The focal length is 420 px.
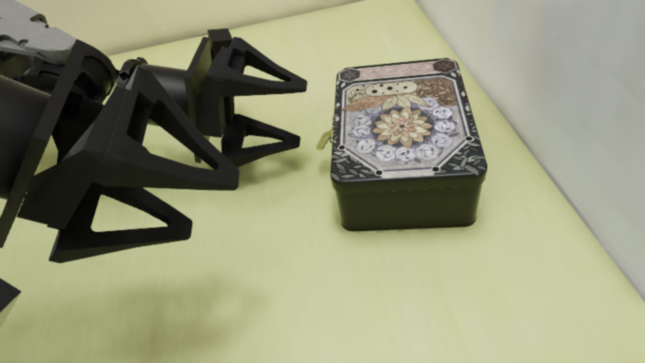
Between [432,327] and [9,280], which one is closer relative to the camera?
[432,327]

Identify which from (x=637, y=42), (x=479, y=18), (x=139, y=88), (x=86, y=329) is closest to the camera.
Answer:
(x=139, y=88)

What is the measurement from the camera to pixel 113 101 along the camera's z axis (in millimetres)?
199

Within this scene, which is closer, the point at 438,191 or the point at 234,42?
the point at 438,191

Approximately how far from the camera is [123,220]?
449 millimetres

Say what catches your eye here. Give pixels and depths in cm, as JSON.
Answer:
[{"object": "printed metal box", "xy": [401, 146], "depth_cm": 36.4}]

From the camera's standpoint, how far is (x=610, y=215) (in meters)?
0.338

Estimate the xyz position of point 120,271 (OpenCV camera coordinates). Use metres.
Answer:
(-0.192, 0.086, 0.404)

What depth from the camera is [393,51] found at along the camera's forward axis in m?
0.596

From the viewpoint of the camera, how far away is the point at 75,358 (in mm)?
350

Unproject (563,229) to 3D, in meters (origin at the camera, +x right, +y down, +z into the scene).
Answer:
(0.207, 0.041, 0.364)

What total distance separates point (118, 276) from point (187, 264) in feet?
0.220

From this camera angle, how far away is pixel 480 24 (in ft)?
1.606

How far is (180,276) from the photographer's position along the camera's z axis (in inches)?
15.38

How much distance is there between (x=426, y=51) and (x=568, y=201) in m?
0.290

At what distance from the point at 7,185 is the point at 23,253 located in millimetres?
301

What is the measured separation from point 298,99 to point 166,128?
33.0 cm

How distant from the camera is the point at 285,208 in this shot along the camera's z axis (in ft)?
1.402
